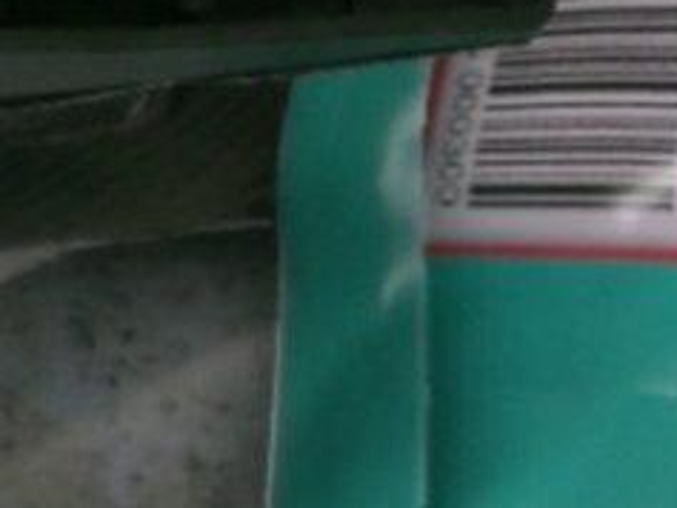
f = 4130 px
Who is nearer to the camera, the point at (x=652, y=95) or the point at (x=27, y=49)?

The point at (x=27, y=49).

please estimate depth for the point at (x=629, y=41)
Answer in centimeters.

33.2 cm.

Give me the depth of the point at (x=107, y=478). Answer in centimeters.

34.4 cm.

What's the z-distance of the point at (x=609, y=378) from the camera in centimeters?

32.2 cm.

